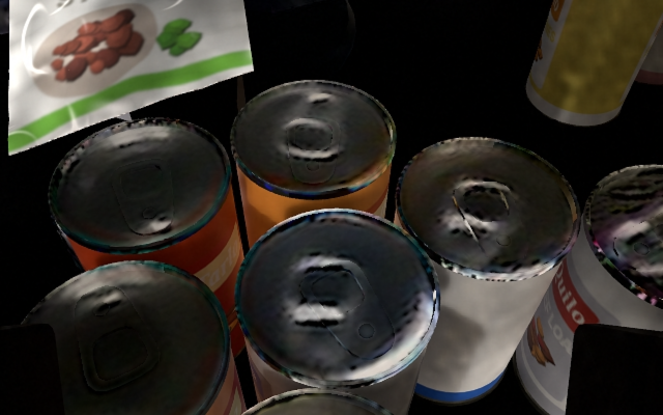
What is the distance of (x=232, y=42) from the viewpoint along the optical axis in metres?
0.223

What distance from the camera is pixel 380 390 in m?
0.149

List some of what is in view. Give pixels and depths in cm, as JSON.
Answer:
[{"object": "can", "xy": [323, 322], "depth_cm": 15.2}]

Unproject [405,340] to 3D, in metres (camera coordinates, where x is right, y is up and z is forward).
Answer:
(0.018, -0.033, 0.149)

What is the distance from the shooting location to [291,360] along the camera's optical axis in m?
0.146

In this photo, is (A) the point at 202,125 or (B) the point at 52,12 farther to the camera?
(A) the point at 202,125

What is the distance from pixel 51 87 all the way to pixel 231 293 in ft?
0.351

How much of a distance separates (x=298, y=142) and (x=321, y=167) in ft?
0.048

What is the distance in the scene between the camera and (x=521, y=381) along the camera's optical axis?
23.0 cm

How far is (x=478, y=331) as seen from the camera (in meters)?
0.184

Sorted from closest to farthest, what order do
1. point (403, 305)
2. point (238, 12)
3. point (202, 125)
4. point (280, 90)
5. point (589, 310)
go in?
point (403, 305), point (589, 310), point (280, 90), point (238, 12), point (202, 125)

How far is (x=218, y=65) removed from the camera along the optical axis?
22.0cm

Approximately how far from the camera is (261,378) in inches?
6.32

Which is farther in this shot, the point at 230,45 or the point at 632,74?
the point at 632,74

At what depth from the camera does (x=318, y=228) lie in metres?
0.172

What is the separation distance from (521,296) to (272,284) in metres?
0.070

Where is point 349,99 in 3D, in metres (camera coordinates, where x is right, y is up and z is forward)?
(0.006, 0.037, 0.209)

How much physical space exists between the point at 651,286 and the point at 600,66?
0.547 feet
